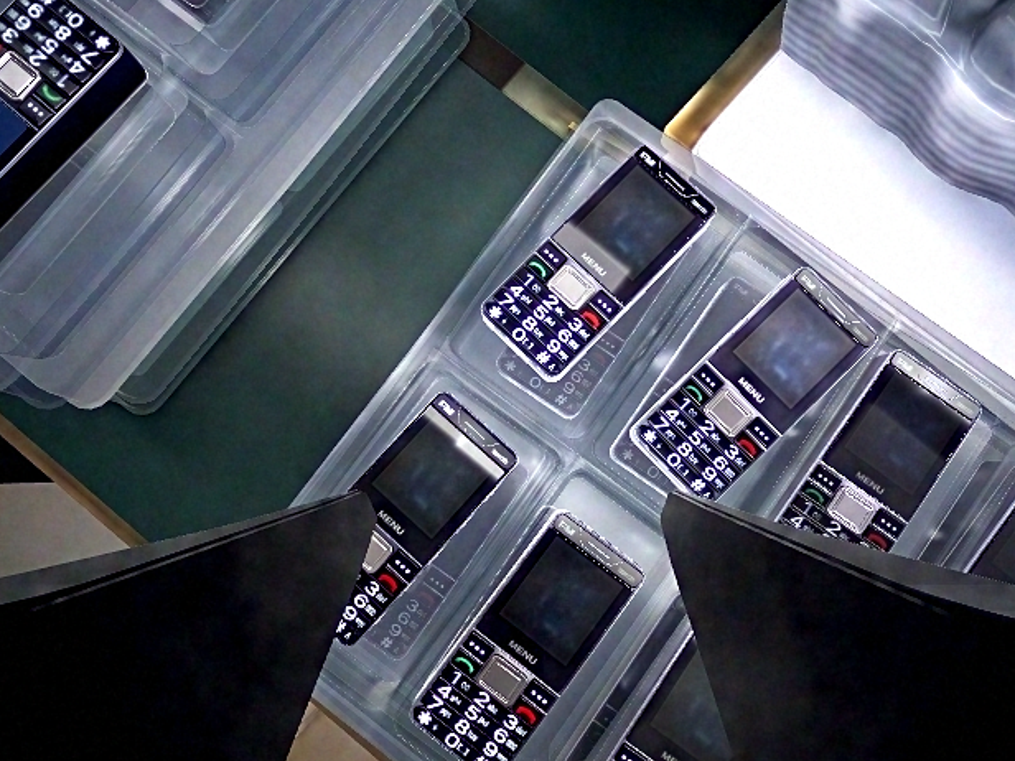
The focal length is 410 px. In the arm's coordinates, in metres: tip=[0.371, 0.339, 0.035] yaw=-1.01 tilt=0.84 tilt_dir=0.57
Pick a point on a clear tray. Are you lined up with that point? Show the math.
Clear tray: pixel (221, 289)
Spot straight below the gripper: (528, 486)
Offset right in the image ≈ -0.170 m
Offset up in the image ≈ 0.107 m
Image right, in the arm's axes = (cos(yaw), sin(yaw)) = (cos(-1.01), sin(-1.01)) = (0.532, -0.847)
Image up, in the arm's axes = (-sin(yaw), cos(yaw)) = (0.847, 0.532)
Move = offset right × image right + offset up × image up = -0.170 × (0.532, -0.847) + 0.107 × (0.847, 0.532) = (0.000, 0.201) m
Target = tip + move = (0.371, 0.339) + (0.000, 0.201) = (0.371, 0.540) m
Distance to move = √(0.000² + 0.201²) = 0.201 m
Lined up (within 0.02 m)? 0.201 ≥ 0.02, so no
